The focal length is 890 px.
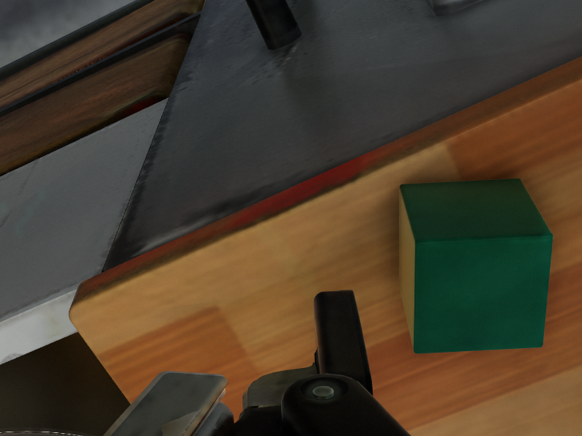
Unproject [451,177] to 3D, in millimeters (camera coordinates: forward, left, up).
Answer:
(213, -38, 10)

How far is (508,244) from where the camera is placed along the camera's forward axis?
187mm

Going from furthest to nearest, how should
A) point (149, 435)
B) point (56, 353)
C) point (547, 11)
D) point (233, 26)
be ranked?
point (233, 26) → point (56, 353) → point (547, 11) → point (149, 435)

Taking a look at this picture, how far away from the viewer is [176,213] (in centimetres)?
25.4

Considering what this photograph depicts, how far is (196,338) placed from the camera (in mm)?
233

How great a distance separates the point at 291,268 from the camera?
0.735ft

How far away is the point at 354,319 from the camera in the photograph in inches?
5.86

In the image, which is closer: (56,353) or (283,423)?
(283,423)

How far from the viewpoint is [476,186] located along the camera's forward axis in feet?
0.685

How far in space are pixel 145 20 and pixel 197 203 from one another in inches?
16.33

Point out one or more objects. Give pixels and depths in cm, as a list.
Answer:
- green block (449, 254): 18.8 cm

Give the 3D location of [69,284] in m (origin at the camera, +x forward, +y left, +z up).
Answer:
(0.248, 0.062, -0.018)

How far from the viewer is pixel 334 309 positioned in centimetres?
15.3

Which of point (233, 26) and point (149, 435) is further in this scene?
point (233, 26)

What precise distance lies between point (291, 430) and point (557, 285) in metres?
0.130

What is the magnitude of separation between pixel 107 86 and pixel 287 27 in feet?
0.625

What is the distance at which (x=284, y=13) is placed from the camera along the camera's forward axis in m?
0.357

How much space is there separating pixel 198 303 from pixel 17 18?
61.9 centimetres
